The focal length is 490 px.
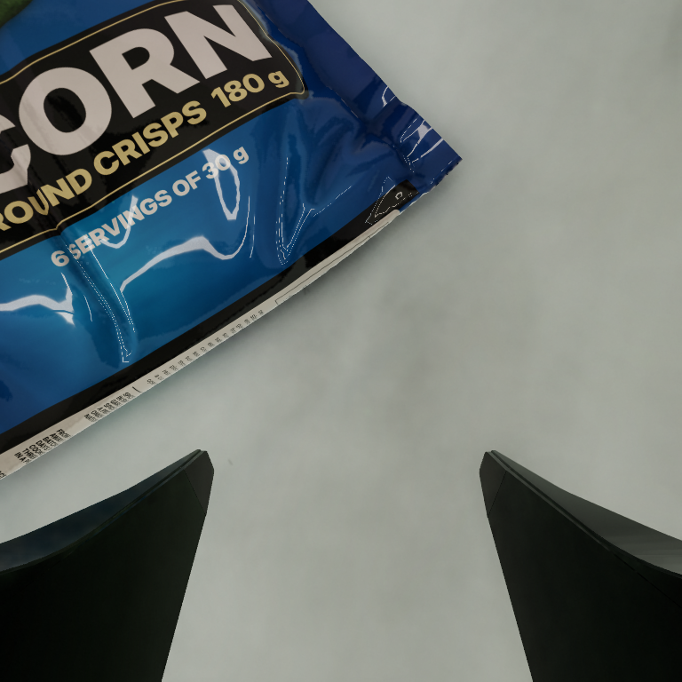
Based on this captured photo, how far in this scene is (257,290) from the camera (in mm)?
198

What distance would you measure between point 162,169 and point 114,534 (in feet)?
0.451

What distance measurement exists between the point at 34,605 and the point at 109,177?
0.500 feet

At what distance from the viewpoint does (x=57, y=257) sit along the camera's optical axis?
0.581ft

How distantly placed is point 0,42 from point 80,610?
7.68 inches

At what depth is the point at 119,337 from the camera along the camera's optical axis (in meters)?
0.190

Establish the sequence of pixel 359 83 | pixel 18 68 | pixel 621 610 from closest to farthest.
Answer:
pixel 621 610 → pixel 18 68 → pixel 359 83

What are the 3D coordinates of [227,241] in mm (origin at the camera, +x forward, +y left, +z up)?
(189, 44, 38)

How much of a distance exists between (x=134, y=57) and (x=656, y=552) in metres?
0.212

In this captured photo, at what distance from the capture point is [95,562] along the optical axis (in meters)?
0.083

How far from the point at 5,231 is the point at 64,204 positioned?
0.070ft

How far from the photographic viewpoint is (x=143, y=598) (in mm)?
101

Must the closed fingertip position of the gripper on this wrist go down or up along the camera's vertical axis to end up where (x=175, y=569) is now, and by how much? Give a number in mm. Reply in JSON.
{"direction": "down", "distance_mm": 26}

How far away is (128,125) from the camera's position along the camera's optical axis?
0.587 feet

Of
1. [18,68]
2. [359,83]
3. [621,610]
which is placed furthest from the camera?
[359,83]

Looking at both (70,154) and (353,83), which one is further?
(353,83)

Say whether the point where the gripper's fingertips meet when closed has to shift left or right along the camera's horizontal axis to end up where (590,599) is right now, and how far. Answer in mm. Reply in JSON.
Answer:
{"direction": "right", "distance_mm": 41}

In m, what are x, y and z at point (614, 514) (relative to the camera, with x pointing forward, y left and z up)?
(0.088, -0.049, -0.031)

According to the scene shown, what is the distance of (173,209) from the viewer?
18.3cm

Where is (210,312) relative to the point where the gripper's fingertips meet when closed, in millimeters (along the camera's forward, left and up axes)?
(56, 52, 40)

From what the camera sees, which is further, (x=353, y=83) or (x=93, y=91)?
(x=353, y=83)

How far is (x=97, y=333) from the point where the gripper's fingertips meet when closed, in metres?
0.108

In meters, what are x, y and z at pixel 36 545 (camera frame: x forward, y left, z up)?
(0.077, 0.048, -0.032)

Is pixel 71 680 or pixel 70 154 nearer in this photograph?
pixel 71 680

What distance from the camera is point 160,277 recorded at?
186 mm

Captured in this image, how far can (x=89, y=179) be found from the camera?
7.03 inches

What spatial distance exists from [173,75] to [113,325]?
0.096 metres
